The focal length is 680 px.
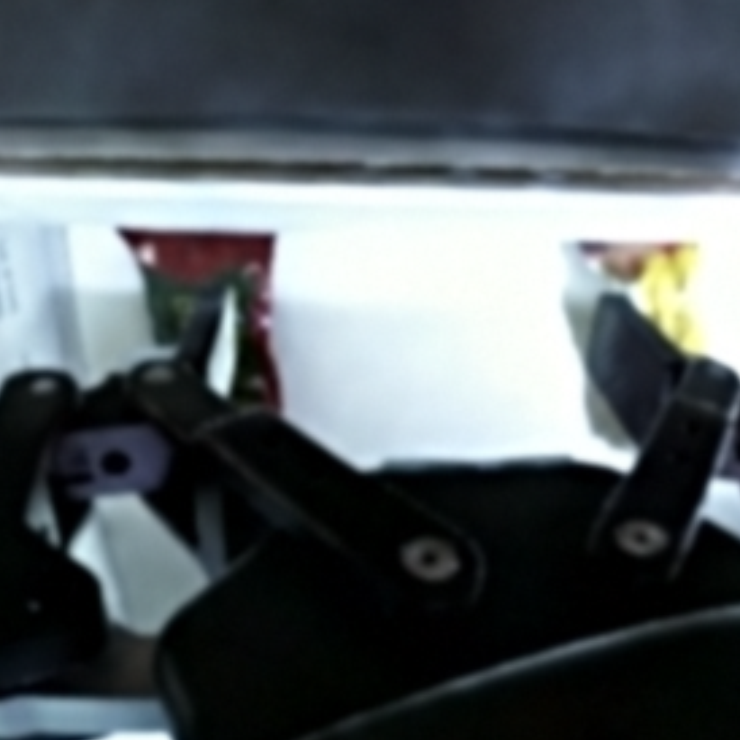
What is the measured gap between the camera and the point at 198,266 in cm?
28.7

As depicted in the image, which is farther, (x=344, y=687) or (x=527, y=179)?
(x=527, y=179)

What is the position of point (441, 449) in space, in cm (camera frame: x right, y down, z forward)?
(4.1, 4.7, 39.2)

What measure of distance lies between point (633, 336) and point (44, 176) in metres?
0.139

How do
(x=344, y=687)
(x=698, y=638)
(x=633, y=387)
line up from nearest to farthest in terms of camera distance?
(x=698, y=638) → (x=344, y=687) → (x=633, y=387)

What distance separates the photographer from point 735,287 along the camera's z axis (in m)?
0.343

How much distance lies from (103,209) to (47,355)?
0.494 feet

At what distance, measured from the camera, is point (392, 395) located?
0.363 metres

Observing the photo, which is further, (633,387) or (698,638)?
(633,387)

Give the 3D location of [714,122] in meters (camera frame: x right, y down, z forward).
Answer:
(0.073, -0.046, 0.123)

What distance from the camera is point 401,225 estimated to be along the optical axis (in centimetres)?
21.8

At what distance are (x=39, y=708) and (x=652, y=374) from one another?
0.120 metres

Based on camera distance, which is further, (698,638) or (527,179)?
(527,179)

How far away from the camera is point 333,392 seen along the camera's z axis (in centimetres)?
35.8

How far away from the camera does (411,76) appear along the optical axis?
11.3cm

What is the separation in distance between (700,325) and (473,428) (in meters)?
0.135

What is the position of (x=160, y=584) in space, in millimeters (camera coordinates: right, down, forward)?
(-144, 162, 466)

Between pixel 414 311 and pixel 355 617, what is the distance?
0.263 m

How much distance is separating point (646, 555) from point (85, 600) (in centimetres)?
6.2

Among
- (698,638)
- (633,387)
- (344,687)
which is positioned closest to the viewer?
(698,638)

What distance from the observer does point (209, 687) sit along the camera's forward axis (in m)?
0.065

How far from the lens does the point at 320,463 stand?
0.087m

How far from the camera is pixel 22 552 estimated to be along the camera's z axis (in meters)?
0.072
